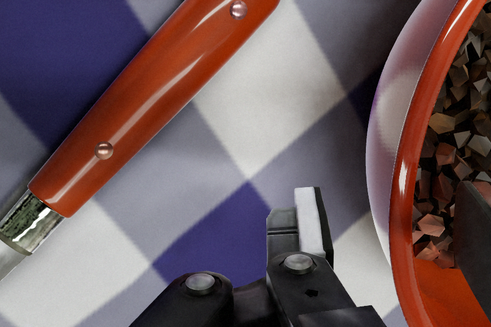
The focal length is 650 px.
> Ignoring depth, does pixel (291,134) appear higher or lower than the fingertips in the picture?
higher
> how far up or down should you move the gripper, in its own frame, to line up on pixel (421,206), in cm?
1.8 centimeters down
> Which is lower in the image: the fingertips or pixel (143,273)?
pixel (143,273)
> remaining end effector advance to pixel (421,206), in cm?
4.6 centimeters
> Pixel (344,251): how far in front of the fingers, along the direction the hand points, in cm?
5.2 centimeters
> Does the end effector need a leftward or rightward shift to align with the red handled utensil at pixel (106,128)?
left
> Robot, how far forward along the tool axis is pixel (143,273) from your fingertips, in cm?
2.0 centimeters
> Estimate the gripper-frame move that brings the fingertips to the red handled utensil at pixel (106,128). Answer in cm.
7.3 centimeters to the left, 2.1 centimeters up, 0.8 centimeters forward
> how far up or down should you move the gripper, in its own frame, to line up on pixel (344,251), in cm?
3.8 centimeters down
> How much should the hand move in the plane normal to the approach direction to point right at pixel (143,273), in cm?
6.8 centimeters to the left, 2.9 centimeters down
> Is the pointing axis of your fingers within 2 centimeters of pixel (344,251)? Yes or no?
no
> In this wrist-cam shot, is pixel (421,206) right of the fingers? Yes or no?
yes
